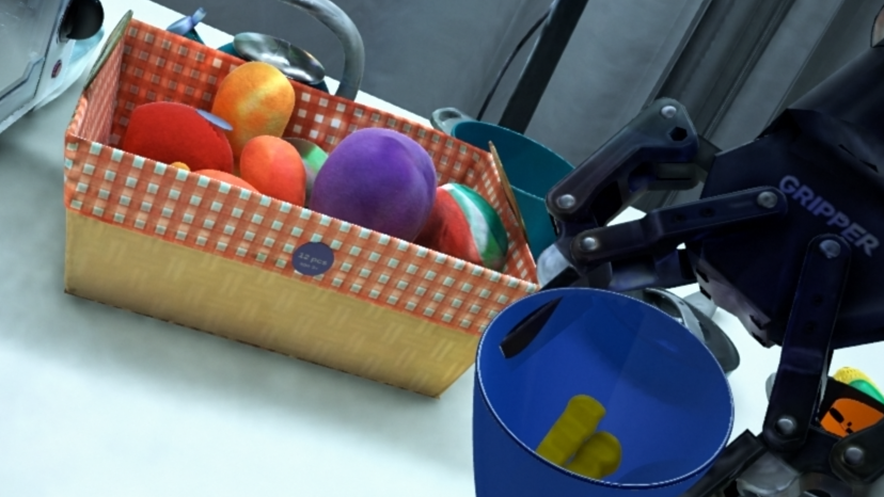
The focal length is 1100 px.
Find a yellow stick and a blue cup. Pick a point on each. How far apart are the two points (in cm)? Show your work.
Yellow stick: at (568, 427), depth ≈ 37.0 cm
Blue cup: at (644, 387), depth ≈ 36.9 cm
Gap in the image plane ≈ 2.9 cm
Depth gap = 37.0 - 36.9 = 0.1 cm
Straight-line distance = √(gap in the image plane² + depth gap²) = √(2.9² + 0.1²) = 2.9 cm
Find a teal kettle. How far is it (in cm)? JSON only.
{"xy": [348, 87], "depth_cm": 79.1}
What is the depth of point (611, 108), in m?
1.393
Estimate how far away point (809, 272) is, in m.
0.329
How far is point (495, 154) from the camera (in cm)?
64.4
